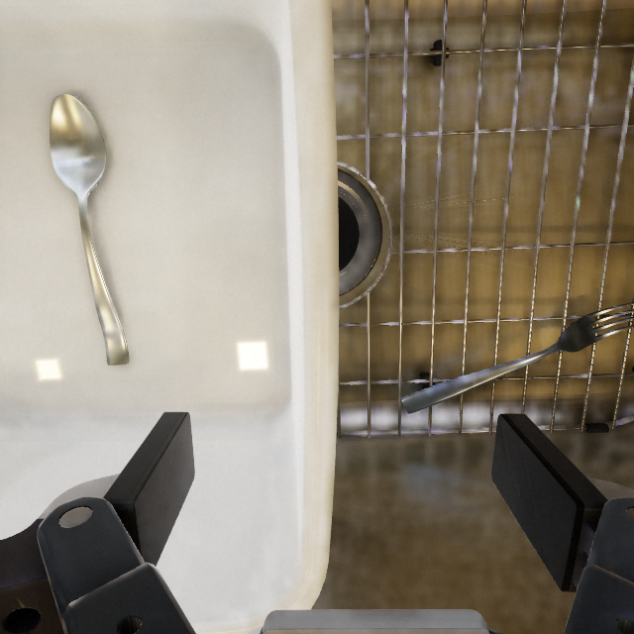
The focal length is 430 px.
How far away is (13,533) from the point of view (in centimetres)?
26.7

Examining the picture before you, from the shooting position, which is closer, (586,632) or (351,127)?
(586,632)

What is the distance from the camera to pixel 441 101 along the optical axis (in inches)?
12.16

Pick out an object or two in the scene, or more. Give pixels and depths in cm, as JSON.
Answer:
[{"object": "fork", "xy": [584, 331], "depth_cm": 35.4}, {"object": "metal sink grid", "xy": [425, 379], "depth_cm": 37.3}]

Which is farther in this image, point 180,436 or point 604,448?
point 604,448

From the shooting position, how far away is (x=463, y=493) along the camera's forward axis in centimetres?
32.4

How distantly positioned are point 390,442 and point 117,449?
227 mm

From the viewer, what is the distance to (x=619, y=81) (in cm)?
32.7

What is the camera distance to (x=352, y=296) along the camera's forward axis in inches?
15.17

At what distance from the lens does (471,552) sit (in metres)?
0.277

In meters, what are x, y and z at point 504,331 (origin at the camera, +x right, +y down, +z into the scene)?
(0.168, 0.013, 0.385)

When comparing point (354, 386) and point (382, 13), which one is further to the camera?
point (354, 386)

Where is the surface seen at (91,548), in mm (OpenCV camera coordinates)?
(-36, 37, 69)

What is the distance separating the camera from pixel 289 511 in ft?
0.835

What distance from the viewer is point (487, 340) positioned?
0.387 metres

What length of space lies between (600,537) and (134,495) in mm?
84

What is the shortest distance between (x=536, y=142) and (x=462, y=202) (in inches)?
2.81

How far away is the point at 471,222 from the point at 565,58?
139 millimetres
